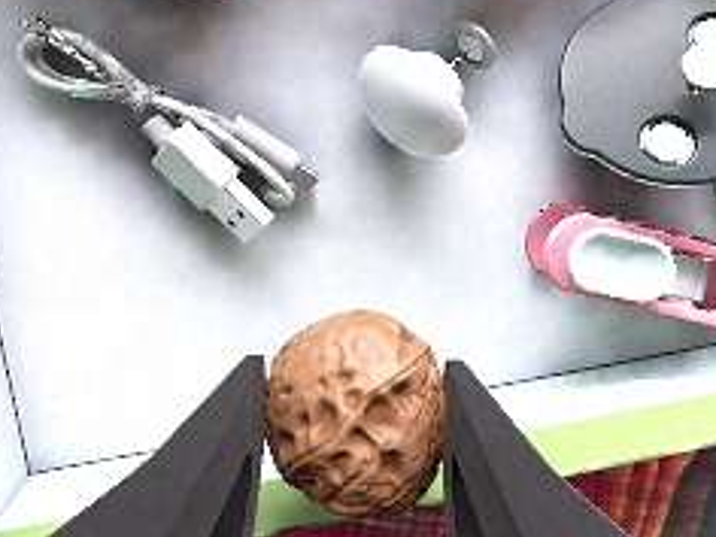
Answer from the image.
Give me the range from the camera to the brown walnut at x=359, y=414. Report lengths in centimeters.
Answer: 9.8
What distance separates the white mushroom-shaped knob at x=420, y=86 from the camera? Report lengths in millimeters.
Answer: 115
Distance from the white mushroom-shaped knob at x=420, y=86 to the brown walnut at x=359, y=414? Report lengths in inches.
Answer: 2.3
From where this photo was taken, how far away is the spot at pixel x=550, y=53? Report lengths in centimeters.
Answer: 14.1
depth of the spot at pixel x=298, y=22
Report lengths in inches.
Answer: 5.3
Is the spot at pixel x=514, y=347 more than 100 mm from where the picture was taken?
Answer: yes
